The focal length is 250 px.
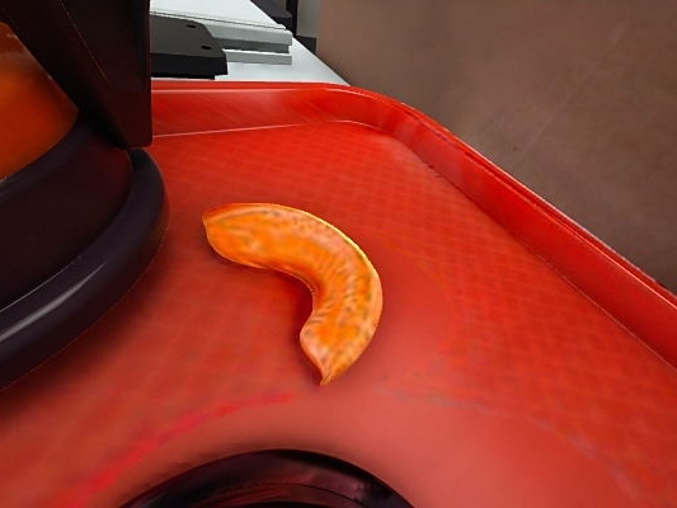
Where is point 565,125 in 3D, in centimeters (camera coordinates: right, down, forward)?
(14.4, -8.1, 14.9)

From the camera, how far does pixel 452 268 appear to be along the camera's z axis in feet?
0.33

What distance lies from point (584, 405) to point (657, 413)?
2.9 centimetres

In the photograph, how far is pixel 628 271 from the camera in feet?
0.32

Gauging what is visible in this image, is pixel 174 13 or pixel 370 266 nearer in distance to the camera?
pixel 370 266

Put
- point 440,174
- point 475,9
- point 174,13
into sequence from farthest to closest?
point 174,13
point 475,9
point 440,174

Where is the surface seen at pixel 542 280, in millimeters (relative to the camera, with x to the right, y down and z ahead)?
(93, 12, 107)

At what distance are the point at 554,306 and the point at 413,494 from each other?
9.1cm

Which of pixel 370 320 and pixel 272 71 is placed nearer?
pixel 370 320

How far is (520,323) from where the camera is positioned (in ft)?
0.30

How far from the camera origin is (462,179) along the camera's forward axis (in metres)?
0.14

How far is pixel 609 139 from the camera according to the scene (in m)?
0.14

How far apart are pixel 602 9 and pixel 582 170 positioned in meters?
0.08

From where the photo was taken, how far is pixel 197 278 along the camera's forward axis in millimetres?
79

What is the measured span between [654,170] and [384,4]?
9.95 inches

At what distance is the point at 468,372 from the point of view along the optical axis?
7.5cm

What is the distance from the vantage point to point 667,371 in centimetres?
8.9
